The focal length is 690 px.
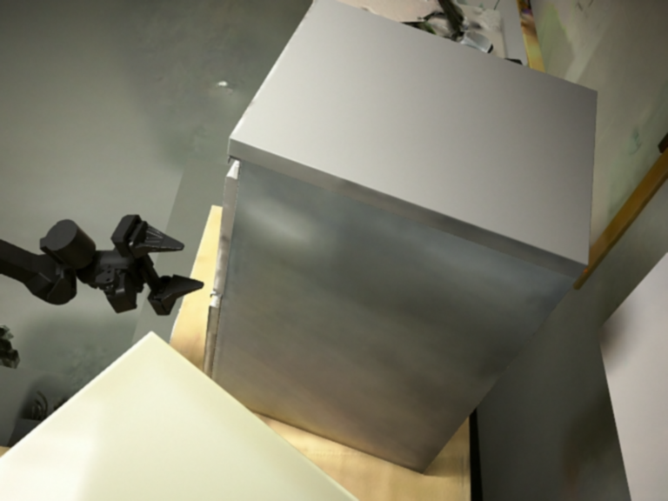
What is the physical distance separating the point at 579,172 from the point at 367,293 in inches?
13.29

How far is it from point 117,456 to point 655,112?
1.456 m

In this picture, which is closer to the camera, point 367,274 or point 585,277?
point 367,274

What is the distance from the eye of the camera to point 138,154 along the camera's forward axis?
2.960 m

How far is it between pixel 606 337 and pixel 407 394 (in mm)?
331

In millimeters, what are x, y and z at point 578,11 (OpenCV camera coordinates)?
(741, -723, 2100)

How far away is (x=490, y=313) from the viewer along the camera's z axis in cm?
95.5

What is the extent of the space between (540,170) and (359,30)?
13.91 inches

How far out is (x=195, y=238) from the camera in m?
2.734

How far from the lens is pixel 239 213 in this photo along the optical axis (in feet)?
3.123

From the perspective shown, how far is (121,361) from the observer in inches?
21.33

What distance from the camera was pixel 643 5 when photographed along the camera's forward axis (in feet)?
5.605

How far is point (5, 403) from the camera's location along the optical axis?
2.179m

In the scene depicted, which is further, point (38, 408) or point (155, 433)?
point (38, 408)

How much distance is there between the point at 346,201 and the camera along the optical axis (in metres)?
0.878

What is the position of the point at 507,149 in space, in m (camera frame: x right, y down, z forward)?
(0.238, -0.139, 0.950)

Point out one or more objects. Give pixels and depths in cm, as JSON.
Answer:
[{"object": "light grey filing cabinet", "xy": [435, 151], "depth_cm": 91.6}]

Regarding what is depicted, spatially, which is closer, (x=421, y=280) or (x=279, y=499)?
(x=279, y=499)
